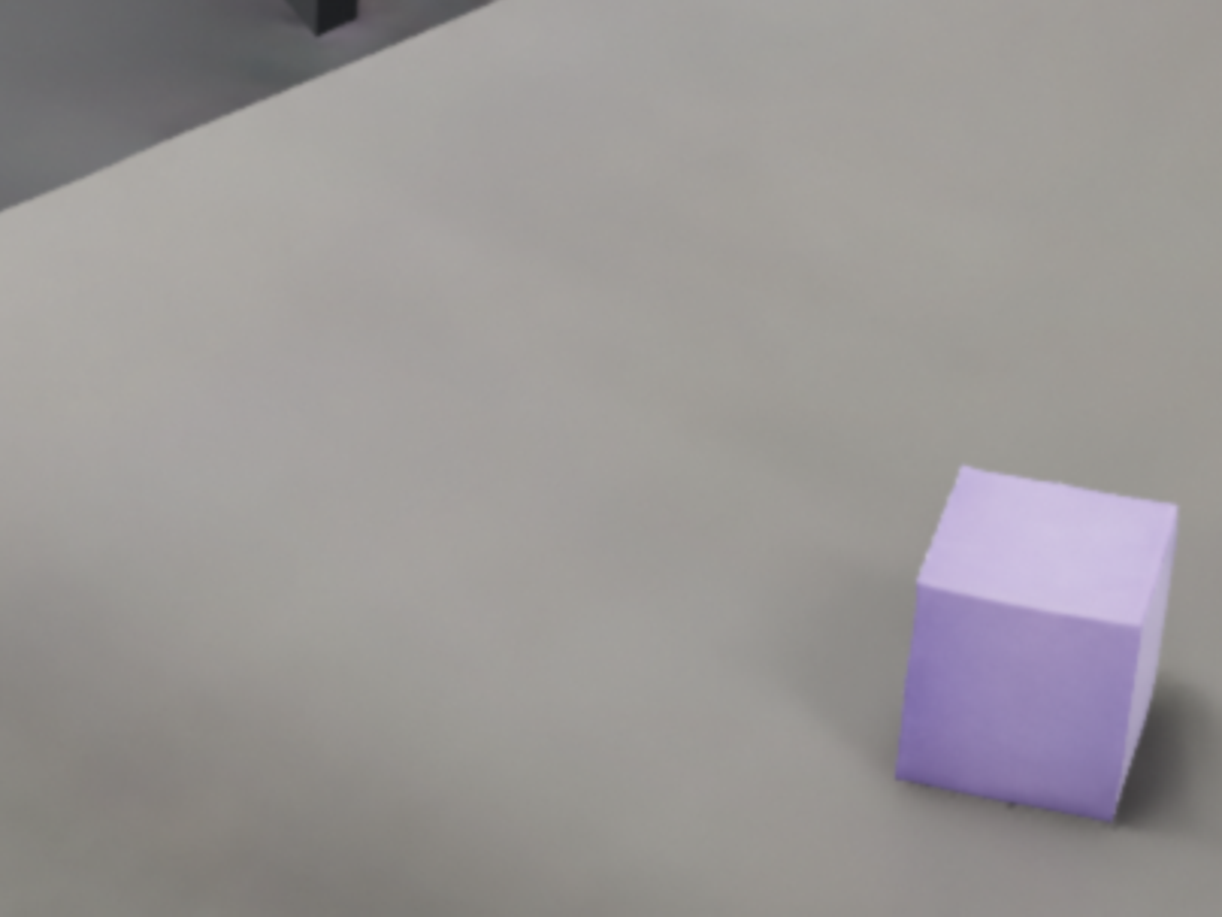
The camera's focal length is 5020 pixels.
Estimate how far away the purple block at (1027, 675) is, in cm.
132.5
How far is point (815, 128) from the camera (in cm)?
161.5
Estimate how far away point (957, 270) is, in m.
1.544
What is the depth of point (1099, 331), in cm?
152.0
